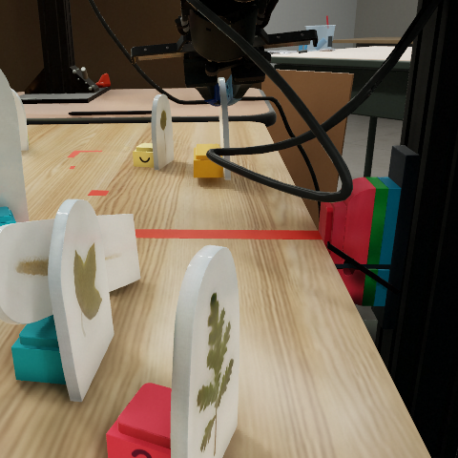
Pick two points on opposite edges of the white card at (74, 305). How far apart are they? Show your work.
Physical size: about 8.0 cm
Edge pixels: (48, 382), (100, 229)
Apparent size = sqrt((100 - 48)^2 + (382 - 229)^2) = 162 px
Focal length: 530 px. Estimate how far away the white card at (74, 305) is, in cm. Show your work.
Distance = focal length * physical size / apparent size = 530 * 8.0 / 162 = 26.2 cm
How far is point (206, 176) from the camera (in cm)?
57.0
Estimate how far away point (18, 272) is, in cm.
24.5
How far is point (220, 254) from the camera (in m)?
0.175
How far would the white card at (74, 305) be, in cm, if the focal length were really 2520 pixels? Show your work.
Distance = focal length * physical size / apparent size = 2520 * 8.0 / 162 = 124.4 cm
